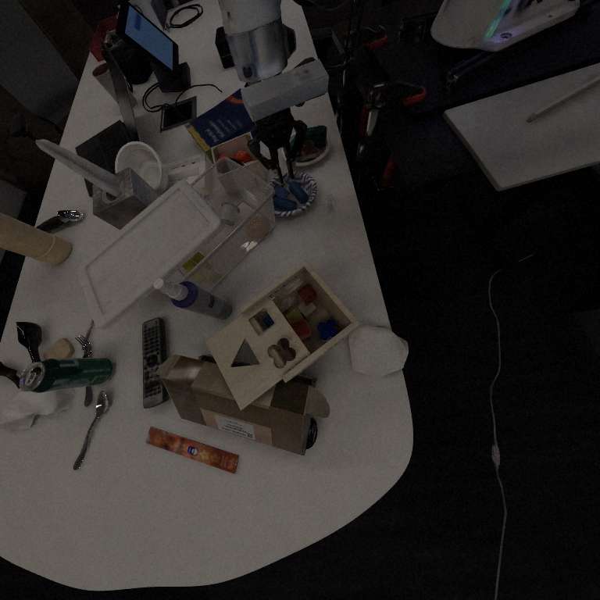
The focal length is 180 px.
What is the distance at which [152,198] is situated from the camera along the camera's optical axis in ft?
1.71

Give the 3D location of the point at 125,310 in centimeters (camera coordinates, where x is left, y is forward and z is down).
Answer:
(35.1, 36.7, 2.1)

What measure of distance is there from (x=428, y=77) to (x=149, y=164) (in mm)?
784

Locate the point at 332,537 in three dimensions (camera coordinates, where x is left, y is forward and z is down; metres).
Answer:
(-0.155, 0.876, 1.137)

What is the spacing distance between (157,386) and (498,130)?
82.7 cm

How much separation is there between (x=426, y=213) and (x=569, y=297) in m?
0.88

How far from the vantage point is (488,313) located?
1039mm

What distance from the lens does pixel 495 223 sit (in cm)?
103.4

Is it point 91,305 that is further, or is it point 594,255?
point 594,255

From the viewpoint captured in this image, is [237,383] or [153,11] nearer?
[237,383]

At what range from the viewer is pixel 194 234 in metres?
0.39

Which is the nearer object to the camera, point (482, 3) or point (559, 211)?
point (482, 3)

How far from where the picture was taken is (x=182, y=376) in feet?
1.00

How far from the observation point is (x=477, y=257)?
1.13m

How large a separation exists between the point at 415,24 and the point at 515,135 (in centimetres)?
34.0

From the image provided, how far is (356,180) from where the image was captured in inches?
56.71

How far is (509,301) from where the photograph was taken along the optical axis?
1.04 metres
